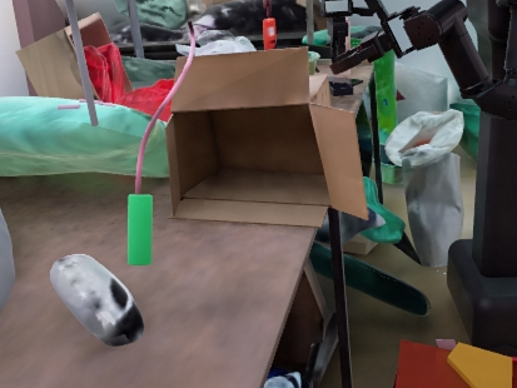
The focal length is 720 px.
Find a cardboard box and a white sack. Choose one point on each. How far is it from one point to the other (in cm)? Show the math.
Cardboard box: at (277, 169), depth: about 169.3 cm
White sack: at (423, 157), depth: about 263.6 cm
Offset across the image: about 51.5 cm
Depth offset = 263.6 - 169.3 = 94.3 cm
Distance = sqrt(offset across the image^2 + depth offset^2) = sqrt(51.5^2 + 94.3^2) = 107.4 cm
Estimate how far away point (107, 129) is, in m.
1.425
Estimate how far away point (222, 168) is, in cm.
173.7
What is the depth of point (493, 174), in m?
2.064
